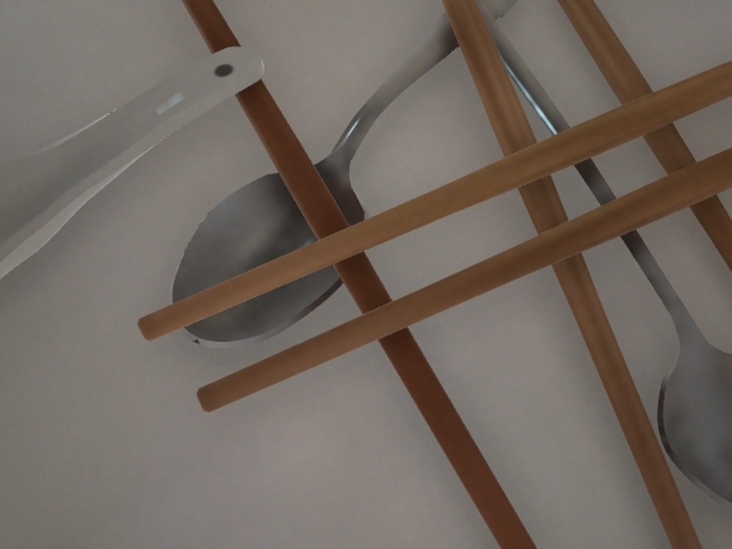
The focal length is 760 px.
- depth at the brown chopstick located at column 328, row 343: 14cm
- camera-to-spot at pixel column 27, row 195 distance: 19cm
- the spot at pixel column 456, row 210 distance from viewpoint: 16cm
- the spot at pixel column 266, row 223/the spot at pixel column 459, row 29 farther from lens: The spot at pixel column 459, row 29
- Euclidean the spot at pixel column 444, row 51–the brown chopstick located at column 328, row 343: 11cm
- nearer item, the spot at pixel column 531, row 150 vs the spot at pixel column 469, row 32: The spot at pixel column 531, row 150
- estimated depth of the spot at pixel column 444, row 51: 21cm
